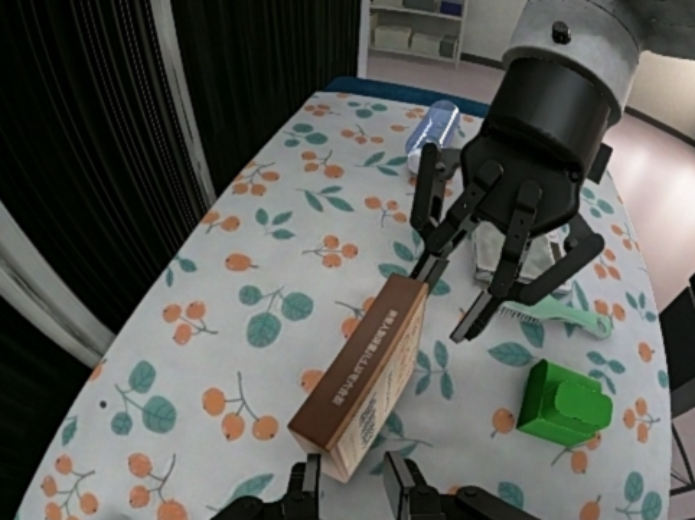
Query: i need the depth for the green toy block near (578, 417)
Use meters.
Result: 0.192
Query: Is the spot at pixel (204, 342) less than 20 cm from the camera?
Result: nope
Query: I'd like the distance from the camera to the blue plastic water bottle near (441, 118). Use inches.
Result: 18.1
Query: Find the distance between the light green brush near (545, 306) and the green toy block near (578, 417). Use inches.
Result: 5.2
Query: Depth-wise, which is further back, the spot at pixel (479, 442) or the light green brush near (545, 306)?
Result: light green brush near (545, 306)
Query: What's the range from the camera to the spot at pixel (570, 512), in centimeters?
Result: 19.0
